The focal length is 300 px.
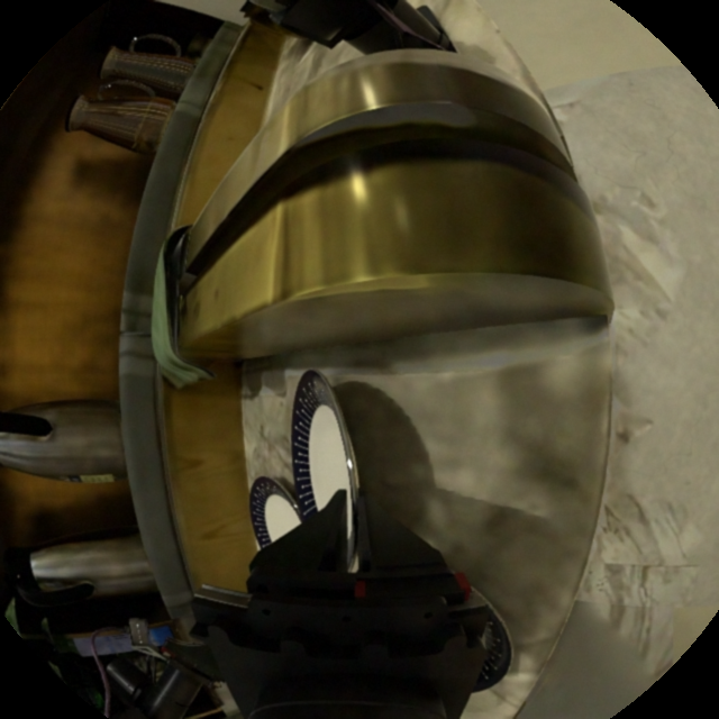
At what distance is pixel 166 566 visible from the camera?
12.24 inches

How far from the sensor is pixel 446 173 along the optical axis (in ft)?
0.236

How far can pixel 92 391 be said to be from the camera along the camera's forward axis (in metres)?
0.415

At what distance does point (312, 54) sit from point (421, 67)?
0.498 meters

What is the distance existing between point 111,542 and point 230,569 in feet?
0.679

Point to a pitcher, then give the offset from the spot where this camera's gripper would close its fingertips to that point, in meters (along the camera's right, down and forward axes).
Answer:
(121,118), offset (-0.438, -0.529, 0.155)

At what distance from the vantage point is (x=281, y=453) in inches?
12.63

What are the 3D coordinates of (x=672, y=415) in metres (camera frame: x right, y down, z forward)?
(0.828, 0.147, 0.480)

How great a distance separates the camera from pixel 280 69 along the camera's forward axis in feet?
1.386

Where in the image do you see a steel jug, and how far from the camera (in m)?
(98,556), 0.267 m

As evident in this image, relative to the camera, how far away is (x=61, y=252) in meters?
0.358

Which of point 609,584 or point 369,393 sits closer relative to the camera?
point 369,393

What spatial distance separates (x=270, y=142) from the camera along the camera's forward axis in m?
0.114

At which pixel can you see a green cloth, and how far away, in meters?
[164,299], 0.225 meters

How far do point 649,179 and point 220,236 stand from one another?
108.6 centimetres

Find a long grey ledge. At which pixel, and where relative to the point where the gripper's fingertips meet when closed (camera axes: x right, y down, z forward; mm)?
(170, 571), offset (-282, 238, 164)

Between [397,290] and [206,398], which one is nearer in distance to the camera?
[397,290]

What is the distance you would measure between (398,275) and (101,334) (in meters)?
0.623

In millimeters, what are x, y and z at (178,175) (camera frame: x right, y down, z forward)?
(-285, -289, 353)

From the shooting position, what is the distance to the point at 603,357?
0.113 m

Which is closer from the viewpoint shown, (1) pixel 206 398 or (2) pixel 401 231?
(2) pixel 401 231
